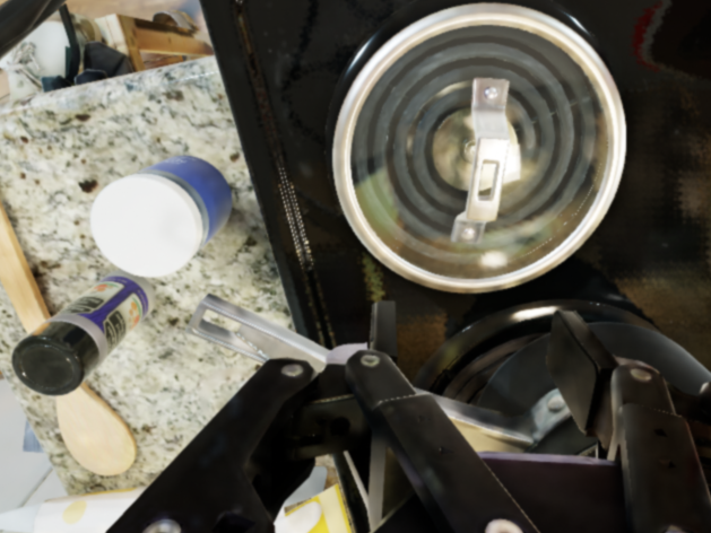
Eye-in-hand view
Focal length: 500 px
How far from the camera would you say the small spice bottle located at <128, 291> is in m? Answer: The distance from the camera to the small spice bottle located at <128, 291> is 0.393 m.
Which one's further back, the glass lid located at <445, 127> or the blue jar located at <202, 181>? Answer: In this photo, of the glass lid located at <445, 127> and the blue jar located at <202, 181>, the more distant one is the blue jar.
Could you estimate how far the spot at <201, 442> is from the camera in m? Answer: The z-distance from the camera to the spot at <201, 442> is 0.094 m.
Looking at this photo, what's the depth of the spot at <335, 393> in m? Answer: In this image, the depth of the spot at <335, 393> is roughly 0.119 m.
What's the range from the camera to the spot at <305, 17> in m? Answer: The spot at <305, 17> is at a depth of 0.292 m.
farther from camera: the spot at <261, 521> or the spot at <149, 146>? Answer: Between the spot at <261, 521> and the spot at <149, 146>, the object deeper in the scene is the spot at <149, 146>.
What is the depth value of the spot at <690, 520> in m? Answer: From the viewpoint of this photo, the spot at <690, 520> is 0.073 m away.
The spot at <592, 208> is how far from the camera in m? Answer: The distance between the camera and the spot at <592, 208> comes out to 0.306 m.
